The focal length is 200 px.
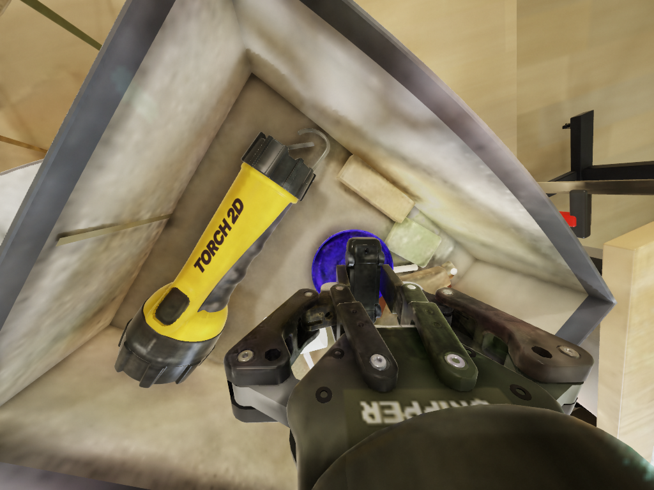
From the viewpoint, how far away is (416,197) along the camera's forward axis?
0.657 feet

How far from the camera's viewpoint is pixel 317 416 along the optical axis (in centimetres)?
5.7

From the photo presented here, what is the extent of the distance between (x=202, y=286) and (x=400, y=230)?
0.605 feet

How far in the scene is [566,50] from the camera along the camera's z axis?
0.92m

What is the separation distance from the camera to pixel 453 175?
0.14m

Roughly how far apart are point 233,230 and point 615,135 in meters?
1.92

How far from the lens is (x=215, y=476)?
0.496ft

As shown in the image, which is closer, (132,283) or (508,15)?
(132,283)

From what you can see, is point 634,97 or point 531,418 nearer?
point 531,418

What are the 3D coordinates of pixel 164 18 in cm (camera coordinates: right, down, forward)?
(-6.1, -8.6, 7.7)

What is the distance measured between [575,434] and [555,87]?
62.10 inches

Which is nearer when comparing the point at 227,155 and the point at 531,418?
the point at 531,418

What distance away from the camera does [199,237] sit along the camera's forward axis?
190mm

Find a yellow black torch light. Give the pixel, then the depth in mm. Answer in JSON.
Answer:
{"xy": [205, 279], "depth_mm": 148}

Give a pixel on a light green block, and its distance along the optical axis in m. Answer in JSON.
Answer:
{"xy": [406, 235], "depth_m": 0.215}

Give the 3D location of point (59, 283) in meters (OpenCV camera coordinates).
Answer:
(-0.144, 0.021, 0.110)

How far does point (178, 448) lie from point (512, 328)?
0.23 m

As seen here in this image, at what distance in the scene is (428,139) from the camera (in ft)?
0.40

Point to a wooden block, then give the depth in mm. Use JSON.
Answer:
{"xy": [354, 175], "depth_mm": 185}

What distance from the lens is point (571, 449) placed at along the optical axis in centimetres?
2.9
